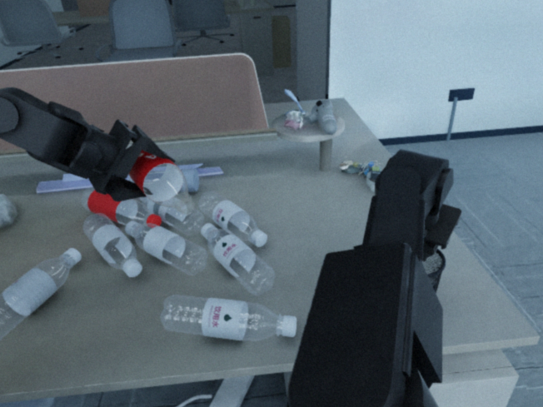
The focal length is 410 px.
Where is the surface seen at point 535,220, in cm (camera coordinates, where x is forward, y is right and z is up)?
(213.9, 136.6, -9.0)

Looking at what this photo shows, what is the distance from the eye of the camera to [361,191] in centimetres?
101.7

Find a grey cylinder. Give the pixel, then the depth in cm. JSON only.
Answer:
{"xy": [326, 123], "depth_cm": 98.1}

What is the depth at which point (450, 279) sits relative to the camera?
29.28 inches

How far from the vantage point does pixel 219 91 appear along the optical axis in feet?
3.214

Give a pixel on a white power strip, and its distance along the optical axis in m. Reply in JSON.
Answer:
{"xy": [228, 401], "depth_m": 1.319}

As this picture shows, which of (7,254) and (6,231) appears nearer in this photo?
(7,254)

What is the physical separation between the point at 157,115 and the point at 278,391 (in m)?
0.981

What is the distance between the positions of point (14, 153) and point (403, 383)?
1.045 metres

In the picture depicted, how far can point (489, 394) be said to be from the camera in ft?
2.236

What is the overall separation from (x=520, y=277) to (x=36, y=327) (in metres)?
1.846

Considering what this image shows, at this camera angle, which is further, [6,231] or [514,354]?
[514,354]

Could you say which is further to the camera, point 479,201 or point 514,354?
point 479,201

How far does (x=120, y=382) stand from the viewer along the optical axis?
59.4 cm

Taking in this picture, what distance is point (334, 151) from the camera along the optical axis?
1.220 metres

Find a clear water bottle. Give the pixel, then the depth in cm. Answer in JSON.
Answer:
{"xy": [200, 310], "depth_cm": 63.1}

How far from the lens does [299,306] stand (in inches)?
27.68

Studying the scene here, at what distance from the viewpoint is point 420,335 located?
1.023 feet

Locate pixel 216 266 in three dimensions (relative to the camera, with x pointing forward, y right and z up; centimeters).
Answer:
(80.1, -10.6, -12.3)

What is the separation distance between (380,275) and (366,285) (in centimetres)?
1.4
